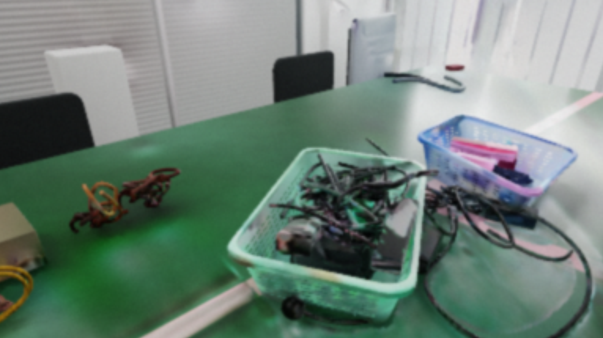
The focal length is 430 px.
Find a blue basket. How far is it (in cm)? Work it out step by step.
Pixel: (562, 151)
Opposite edges: (417, 137), (552, 182)
Apparent size = √((552 - 417)² + (182 - 137)²) = 142 px
Actual size ≈ 32.4 cm
Depth = focal length · actual size / apparent size = 430 · 32.4 / 142 = 98.1 cm
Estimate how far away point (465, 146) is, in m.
1.051
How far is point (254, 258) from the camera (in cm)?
58.6
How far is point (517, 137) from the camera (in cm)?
109.5
